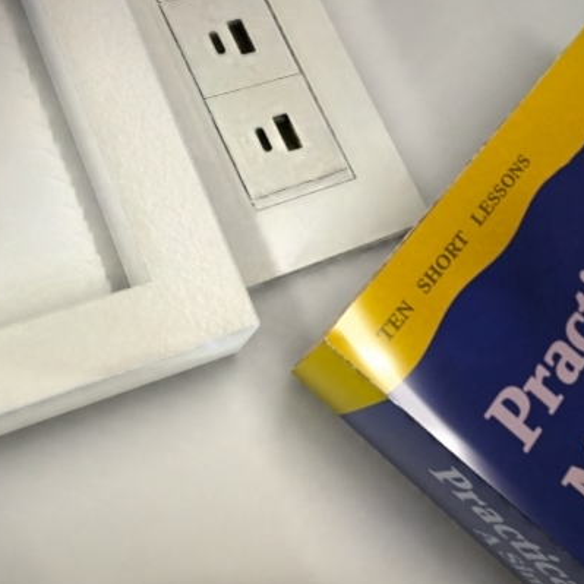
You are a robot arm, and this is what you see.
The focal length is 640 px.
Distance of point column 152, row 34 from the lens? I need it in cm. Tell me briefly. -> 21.9 centimetres or so.
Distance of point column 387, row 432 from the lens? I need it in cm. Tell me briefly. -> 17.9 centimetres or so.
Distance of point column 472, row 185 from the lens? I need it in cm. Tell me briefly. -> 18.7 centimetres or so.
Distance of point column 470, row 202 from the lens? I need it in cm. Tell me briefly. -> 18.5 centimetres or so.
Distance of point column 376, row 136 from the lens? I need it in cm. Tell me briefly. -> 23.1 centimetres or so.
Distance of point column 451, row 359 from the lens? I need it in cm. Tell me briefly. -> 16.8 centimetres or so.
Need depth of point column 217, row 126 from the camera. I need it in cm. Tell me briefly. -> The camera is 21.5 centimetres from point column 217, row 126.
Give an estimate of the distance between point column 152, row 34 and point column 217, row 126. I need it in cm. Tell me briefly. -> About 3.8 centimetres.
